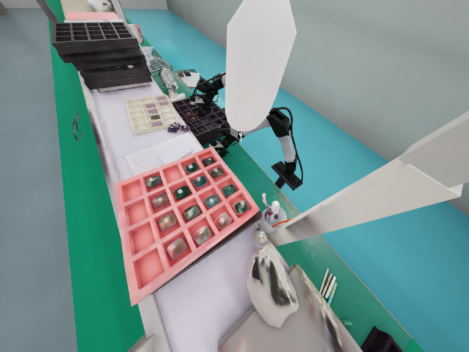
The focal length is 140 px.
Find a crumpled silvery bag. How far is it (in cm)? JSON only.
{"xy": [267, 300], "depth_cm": 31.6}
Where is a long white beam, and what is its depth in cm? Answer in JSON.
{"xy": [366, 195], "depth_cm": 17.4}
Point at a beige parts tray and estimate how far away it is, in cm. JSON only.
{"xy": [143, 126], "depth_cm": 71.6}
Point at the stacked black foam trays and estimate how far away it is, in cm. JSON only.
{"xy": [99, 38], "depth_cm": 71.1}
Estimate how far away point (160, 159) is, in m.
0.61
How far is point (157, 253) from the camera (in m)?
0.35
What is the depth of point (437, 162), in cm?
11.8
